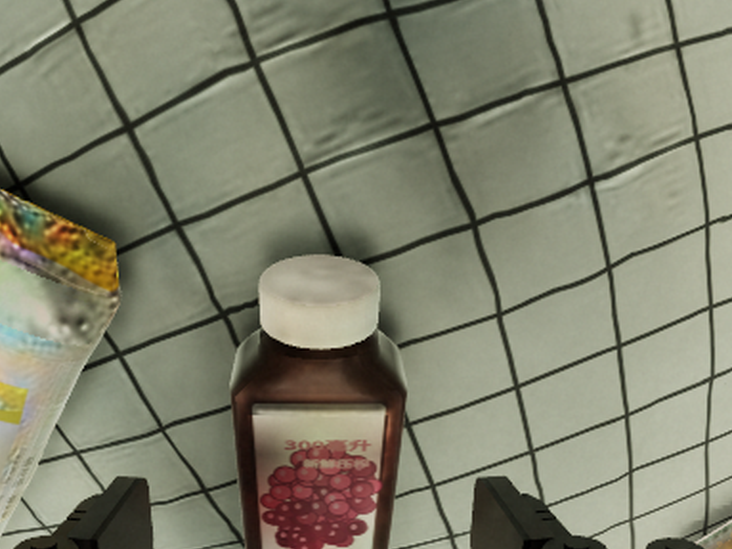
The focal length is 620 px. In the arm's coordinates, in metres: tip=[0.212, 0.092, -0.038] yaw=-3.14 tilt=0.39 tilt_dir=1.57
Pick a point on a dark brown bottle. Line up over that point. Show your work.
Dark brown bottle: at (323, 540)
Spot straight below the gripper: (312, 398)
Gap right in the picture ≈ 0.005 m
Gap up in the picture ≈ -0.066 m
Picture right, in the arm's axes = (cos(yaw), sin(yaw)) = (cos(-3.14), sin(-3.14)) = (-1.000, -0.002)
Picture up, in the arm's axes = (-sin(yaw), cos(yaw)) = (0.002, -1.000)
Move = gap right × picture right + gap up × picture up = 0.005 × (-1.000, -0.002) + (-0.066) × (0.002, -1.000) = (-0.005, 0.066) m
Target = tip + move = (0.212, 0.092) + (-0.005, 0.066) = (0.207, 0.158) m
Distance to move = √((-0.005)² + 0.066²) = 0.066 m
Already lined up (within 0.02 m)? 0.066 ≥ 0.02, so no
